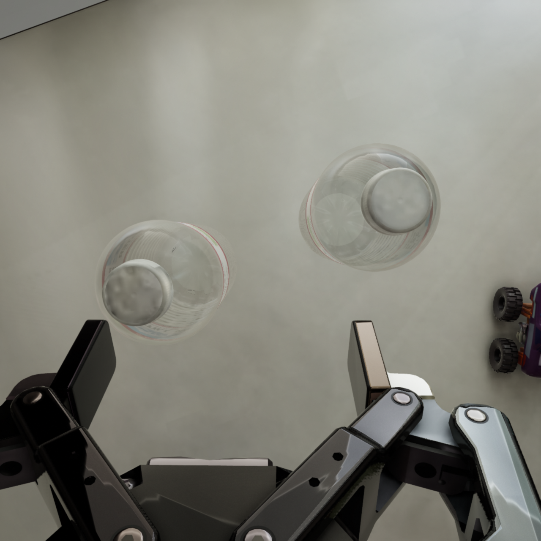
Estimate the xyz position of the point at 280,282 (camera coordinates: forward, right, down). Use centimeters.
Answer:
(40.4, 0.8, 0.9)

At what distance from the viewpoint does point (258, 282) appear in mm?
404

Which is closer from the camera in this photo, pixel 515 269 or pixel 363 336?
pixel 363 336

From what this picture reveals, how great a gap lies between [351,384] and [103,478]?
91 mm

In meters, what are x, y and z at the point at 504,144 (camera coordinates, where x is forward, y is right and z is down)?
(0.396, 0.183, -0.099)

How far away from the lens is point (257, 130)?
395 mm

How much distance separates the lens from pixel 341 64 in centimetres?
39.2

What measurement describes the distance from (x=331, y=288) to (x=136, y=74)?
0.226m

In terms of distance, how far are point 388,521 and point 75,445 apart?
0.373 meters

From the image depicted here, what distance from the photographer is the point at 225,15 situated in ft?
1.276

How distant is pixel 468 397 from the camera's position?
411 mm

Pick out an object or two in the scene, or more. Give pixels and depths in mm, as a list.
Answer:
- toy monster truck [509, 355]: 382 mm

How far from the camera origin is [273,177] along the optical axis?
1.306ft

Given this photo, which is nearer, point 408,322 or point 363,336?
point 363,336

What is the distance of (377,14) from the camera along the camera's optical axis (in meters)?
0.389

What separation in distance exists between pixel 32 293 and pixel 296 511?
362mm

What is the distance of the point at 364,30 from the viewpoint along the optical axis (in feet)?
1.279
